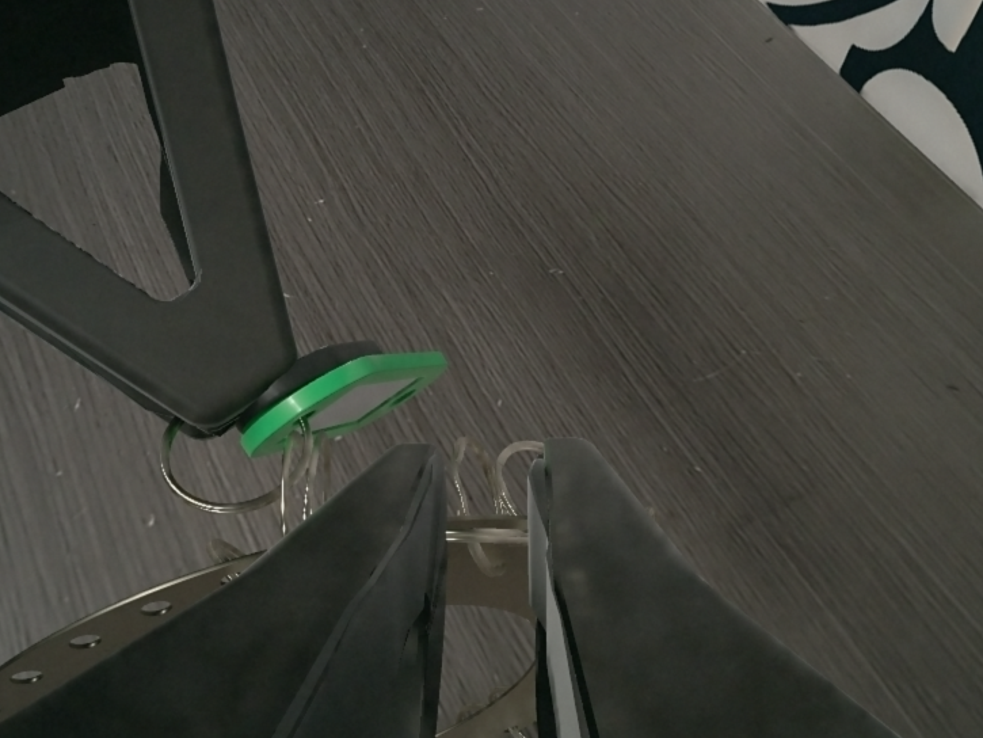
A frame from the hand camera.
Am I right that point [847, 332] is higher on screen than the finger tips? Yes
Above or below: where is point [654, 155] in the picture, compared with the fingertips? Above
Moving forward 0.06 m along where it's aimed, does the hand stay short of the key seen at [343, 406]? No
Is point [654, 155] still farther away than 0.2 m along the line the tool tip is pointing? Yes
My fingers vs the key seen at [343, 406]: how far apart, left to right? Left by 0.024 m
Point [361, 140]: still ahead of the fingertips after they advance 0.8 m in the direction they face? No
